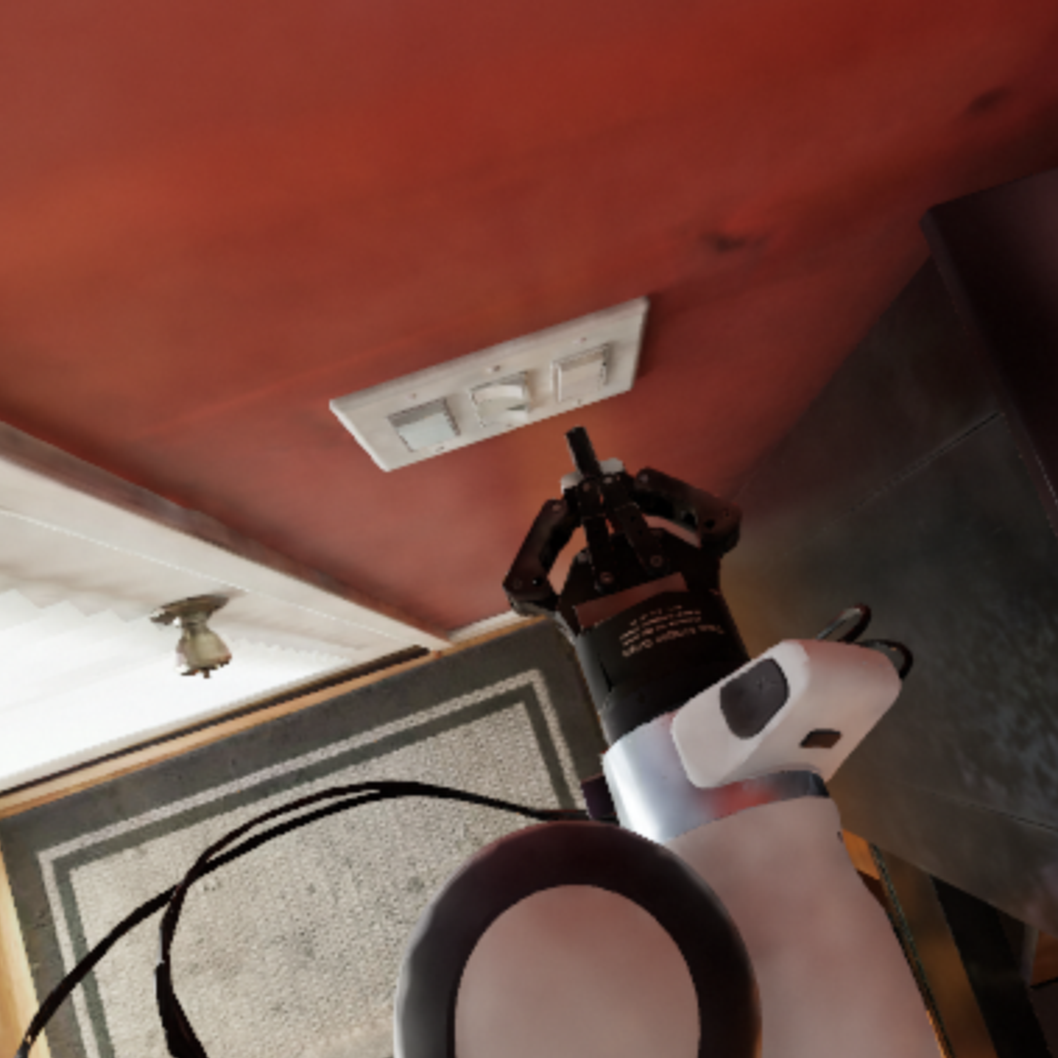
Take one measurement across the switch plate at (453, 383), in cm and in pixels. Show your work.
Actual span ≈ 16.7 cm
Opposite edges: (355, 437), (641, 341)
Span in pixels = √((641 − 355)² + (437 − 341)²) = 302 px
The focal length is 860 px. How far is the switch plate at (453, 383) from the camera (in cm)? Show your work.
Distance from the camera = focal length × actual span / span in pixels = 860 × 16.7 / 302 = 47.6 cm
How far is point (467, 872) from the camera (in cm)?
25.2
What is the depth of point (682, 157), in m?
0.33
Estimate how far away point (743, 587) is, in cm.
100.4
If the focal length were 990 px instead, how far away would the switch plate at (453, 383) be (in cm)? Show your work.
Distance from the camera = focal length × actual span / span in pixels = 990 × 16.7 / 302 = 54.7 cm
